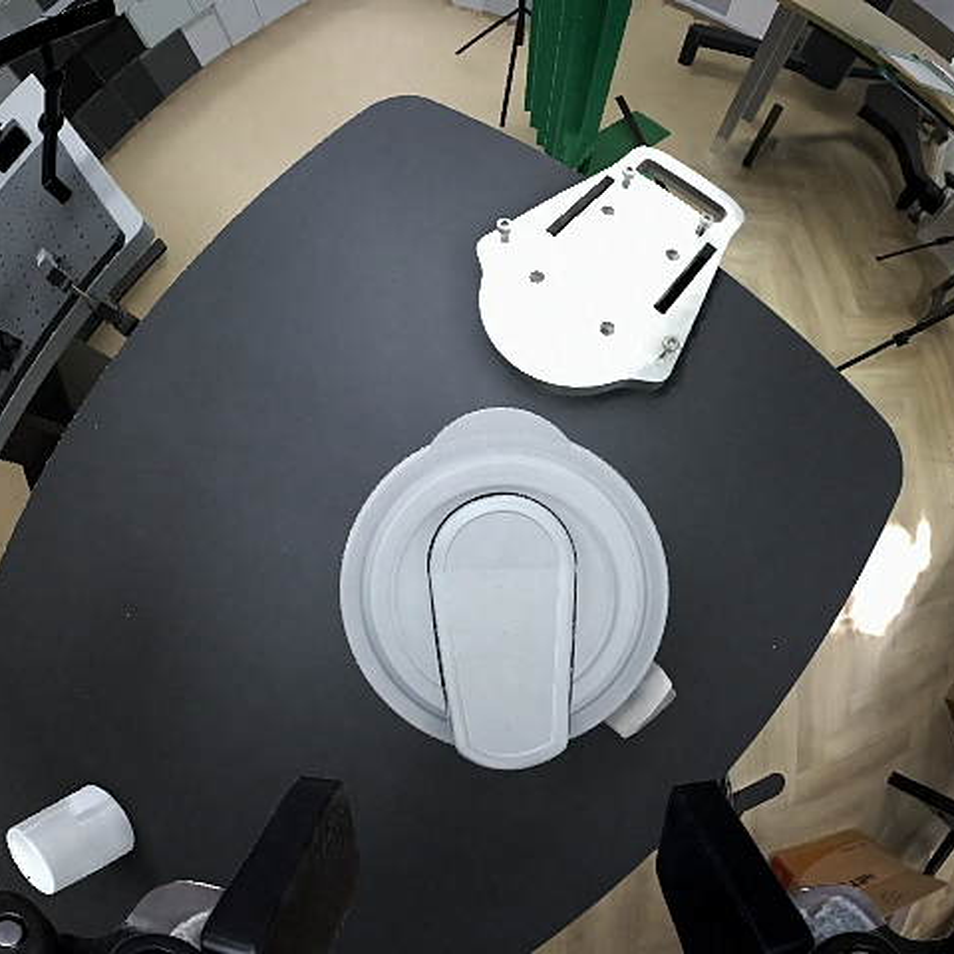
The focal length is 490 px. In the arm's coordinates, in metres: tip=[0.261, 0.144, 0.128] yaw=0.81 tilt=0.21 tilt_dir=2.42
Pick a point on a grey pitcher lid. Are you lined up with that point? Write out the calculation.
Grey pitcher lid: at (547, 571)
Going straight down, the gripper lands at: (508, 733)
Gap right in the image ≈ 0.010 m
Gap up in the image ≈ 0.042 m
Image right, in the arm's axes = (cos(yaw), sin(yaw)) = (cos(0.81), sin(0.81)) = (0.689, 0.724)
Image up, in the arm's axes = (-sin(yaw), cos(yaw)) = (-0.724, 0.689)
Move = gap right × image right + gap up × image up = 0.010 × (0.689, 0.724) + 0.042 × (-0.724, 0.689) = (-0.024, 0.036) m
New position = tip + move = (0.261, 0.144) + (-0.024, 0.036) = (0.237, 0.180) m
Length of the move = √((-0.024)² + 0.036²) = 0.043 m
Lined up (within 0.02 m)? 0.043 ≥ 0.02, so no
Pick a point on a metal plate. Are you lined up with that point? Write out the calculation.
Metal plate: at (549, 293)
Going straight down, the gripper lands at: (508, 733)
Gap right in the image ≈ 0.034 m
Gap up in the image ≈ 0.246 m
Image right, in the arm's axes = (cos(yaw), sin(yaw)) = (cos(0.81), sin(0.81)) = (0.689, 0.724)
Image up, in the arm's axes = (-sin(yaw), cos(yaw)) = (-0.724, 0.689)
Move = gap right × image right + gap up × image up = 0.034 × (0.689, 0.724) + 0.246 × (-0.724, 0.689) = (-0.155, 0.194) m
New position = tip + move = (0.261, 0.144) + (-0.155, 0.194) = (0.106, 0.338) m
Length of the move = √((-0.155)² + 0.194²) = 0.248 m
Lined up (within 0.02 m)? 0.248 ≥ 0.02, so no
